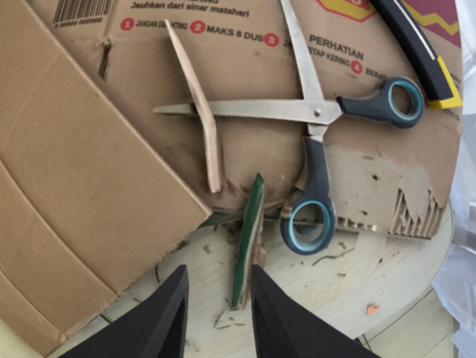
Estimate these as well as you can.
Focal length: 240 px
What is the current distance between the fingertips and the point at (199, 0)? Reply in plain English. Looks like 5.5 inches.
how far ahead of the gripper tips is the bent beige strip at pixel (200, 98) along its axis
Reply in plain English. Close to 1.1 inches.
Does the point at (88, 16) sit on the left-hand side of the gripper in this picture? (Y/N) Y
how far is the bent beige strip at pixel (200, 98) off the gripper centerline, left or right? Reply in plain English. Close to 0.3 inches to the left.
